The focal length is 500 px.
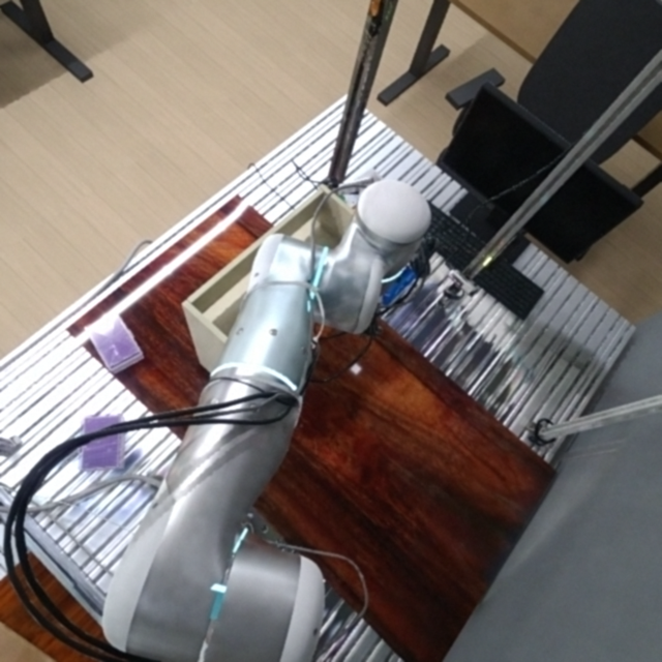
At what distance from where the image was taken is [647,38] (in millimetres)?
1594

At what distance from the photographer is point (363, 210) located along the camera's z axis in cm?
64.4

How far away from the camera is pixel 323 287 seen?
2.014ft

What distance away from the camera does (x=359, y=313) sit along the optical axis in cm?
62.0

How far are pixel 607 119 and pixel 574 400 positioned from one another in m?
0.852

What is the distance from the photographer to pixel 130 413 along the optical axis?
3.990 ft

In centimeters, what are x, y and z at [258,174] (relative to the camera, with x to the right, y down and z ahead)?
(-22.2, -47.8, 151.7)

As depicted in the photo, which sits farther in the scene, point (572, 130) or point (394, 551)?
point (572, 130)

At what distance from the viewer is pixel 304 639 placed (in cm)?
37.7

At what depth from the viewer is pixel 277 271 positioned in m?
0.598

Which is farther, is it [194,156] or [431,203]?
[194,156]

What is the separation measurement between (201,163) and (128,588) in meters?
2.291

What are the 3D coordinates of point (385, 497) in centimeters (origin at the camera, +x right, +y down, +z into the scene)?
(13.6, 41.5, 124.2)

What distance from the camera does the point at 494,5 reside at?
2.001m

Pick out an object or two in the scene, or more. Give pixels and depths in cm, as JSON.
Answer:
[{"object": "purple pipette tip box", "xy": [106, 338], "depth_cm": 120.9}]

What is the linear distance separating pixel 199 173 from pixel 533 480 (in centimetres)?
193.6

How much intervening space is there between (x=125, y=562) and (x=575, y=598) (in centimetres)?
86.7

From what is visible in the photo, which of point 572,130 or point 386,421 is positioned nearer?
point 386,421
